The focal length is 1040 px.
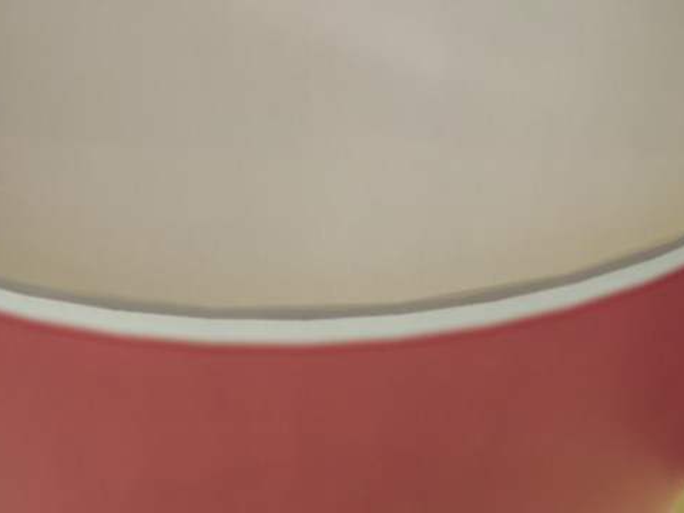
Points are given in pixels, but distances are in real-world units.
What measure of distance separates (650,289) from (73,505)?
2.4 cm

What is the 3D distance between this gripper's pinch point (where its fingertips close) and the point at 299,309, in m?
0.057

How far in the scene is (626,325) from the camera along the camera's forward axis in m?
0.037

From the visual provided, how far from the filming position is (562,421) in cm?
4.0

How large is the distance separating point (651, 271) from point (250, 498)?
1.7 centimetres

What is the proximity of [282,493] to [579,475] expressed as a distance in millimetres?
13

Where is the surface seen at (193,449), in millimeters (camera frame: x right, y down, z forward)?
(-5, 7, 38)

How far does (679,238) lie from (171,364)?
0.059 feet

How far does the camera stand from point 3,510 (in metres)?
0.045

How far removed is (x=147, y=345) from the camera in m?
0.034

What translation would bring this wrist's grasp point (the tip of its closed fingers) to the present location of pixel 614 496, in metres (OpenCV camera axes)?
(0.017, 0.019, -0.040)

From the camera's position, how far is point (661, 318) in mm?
38

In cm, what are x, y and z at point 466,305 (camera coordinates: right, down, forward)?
(0.4, 0.2, 3.3)

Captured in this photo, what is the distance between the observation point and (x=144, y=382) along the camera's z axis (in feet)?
0.115

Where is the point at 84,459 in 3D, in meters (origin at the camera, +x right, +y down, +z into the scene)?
(-0.010, 0.008, 0.039)

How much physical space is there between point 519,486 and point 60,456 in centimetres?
1.8

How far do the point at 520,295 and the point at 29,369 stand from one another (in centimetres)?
1.7

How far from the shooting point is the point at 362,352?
34 millimetres

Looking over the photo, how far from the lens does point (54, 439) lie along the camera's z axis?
39mm

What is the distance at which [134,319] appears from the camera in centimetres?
3.3
